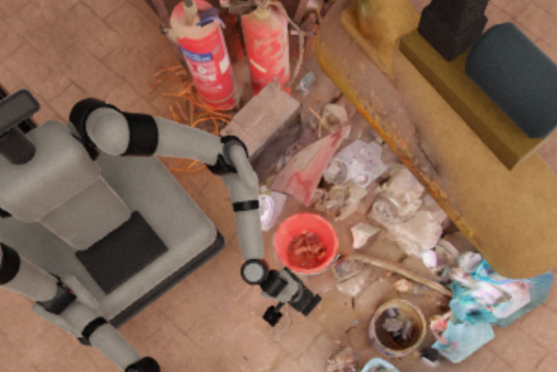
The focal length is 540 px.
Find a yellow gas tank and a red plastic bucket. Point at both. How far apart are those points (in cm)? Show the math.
Yellow gas tank: pixel (444, 77), depth ≈ 140.9 cm
Red plastic bucket: pixel (286, 229), depth ≈ 162.6 cm
Offset across the image ≈ 57.9 cm
Depth offset = 162.6 − 140.9 = 21.7 cm
Straight-line distance = √(offset across the image² + depth offset²) = √(57.9² + 21.7²) = 61.8 cm
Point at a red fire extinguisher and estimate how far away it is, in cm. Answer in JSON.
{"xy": [258, 26], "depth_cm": 146.9}
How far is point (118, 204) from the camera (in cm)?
138.4
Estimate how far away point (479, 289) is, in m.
1.626
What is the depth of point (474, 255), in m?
1.592
